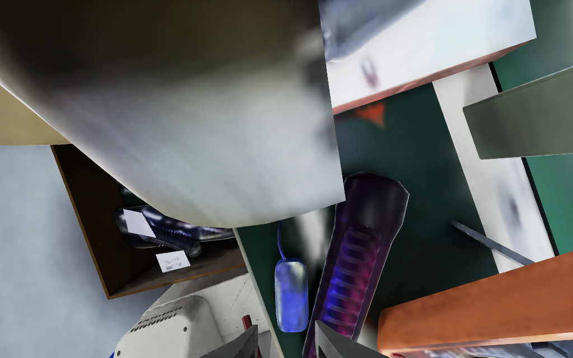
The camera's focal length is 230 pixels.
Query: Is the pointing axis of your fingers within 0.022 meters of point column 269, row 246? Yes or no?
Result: No
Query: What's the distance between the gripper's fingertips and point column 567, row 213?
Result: Approximately 0.312 meters
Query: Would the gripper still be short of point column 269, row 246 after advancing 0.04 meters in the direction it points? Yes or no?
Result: Yes
